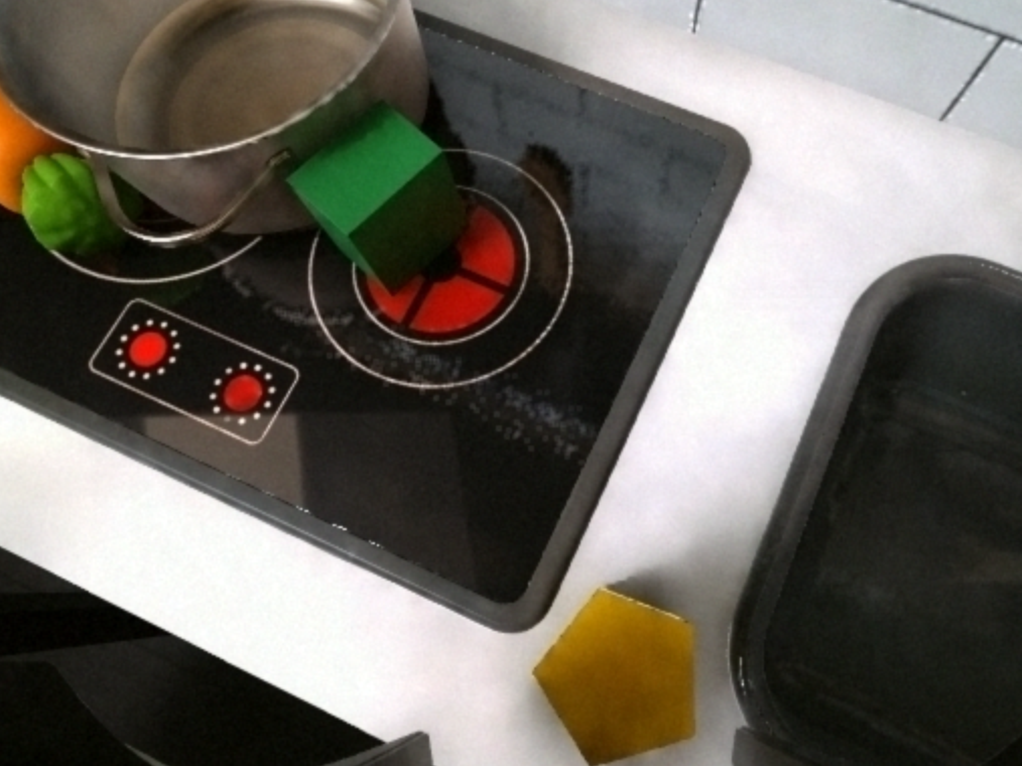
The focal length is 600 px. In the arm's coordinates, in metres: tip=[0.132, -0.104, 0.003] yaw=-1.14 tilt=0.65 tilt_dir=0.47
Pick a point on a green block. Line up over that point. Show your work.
Green block: at (398, 196)
Where the gripper would land: (586, 716)
Gap right in the image ≈ -0.052 m
Gap up in the image ≈ 0.148 m
Image right, in the arm's axes = (cos(yaw), sin(yaw)) = (cos(-1.14), sin(-1.14)) = (0.418, -0.909)
Image up, in the arm's axes = (-sin(yaw), cos(yaw)) = (0.909, 0.418)
Move = gap right × image right + gap up × image up = -0.052 × (0.418, -0.909) + 0.148 × (0.909, 0.418) = (0.113, 0.109) m
Goal = tip + move = (0.132, -0.104) + (0.113, 0.109) = (0.245, 0.005) m
Length of the move = √(0.113² + 0.109²) = 0.157 m
Lined up before the move (within 0.02 m)? 0.157 ≥ 0.02, so no
